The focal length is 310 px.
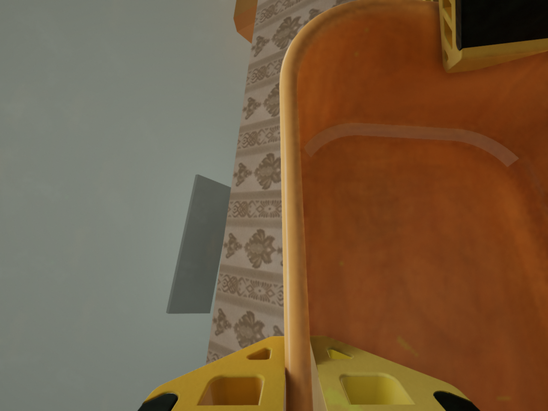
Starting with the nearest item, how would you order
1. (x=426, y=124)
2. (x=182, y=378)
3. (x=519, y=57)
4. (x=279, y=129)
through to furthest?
(x=182, y=378)
(x=519, y=57)
(x=426, y=124)
(x=279, y=129)

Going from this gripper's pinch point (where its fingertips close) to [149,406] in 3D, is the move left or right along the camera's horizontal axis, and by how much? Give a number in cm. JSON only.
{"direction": "left", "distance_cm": 2.9}

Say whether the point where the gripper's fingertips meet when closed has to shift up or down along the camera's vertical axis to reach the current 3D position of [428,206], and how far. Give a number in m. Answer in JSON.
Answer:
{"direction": "up", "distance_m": 0.041}

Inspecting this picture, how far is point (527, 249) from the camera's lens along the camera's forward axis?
15.7 centimetres

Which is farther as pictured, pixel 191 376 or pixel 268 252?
pixel 268 252

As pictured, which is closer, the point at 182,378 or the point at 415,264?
the point at 182,378

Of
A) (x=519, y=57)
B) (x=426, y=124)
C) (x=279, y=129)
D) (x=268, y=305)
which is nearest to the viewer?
(x=519, y=57)

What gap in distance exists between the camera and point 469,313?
141 mm

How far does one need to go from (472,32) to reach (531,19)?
1.7cm

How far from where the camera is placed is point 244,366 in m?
0.068

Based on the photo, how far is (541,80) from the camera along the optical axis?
5.90 inches

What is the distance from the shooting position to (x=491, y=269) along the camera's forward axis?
0.494ft

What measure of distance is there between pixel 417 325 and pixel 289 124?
0.106 meters

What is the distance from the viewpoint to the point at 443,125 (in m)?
0.177

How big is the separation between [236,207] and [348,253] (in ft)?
1.516

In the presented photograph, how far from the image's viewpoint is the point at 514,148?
0.175 metres

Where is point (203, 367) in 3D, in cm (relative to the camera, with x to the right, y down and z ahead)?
(-1.5, 3.6, 6.8)

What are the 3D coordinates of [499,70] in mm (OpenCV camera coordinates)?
(109, -65, 150)

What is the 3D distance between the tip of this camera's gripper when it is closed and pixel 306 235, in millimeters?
67

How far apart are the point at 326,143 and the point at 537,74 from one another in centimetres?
10.4

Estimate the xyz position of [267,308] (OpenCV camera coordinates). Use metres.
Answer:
(-0.010, 0.167, 0.502)

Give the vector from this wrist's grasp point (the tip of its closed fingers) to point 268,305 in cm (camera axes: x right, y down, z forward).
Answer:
(-1.6, 12.1, 41.4)

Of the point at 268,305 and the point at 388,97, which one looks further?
the point at 268,305

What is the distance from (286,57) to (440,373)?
13.9cm

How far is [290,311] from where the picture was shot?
0.232ft

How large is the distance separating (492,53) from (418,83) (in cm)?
4.4

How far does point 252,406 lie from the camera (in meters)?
0.054
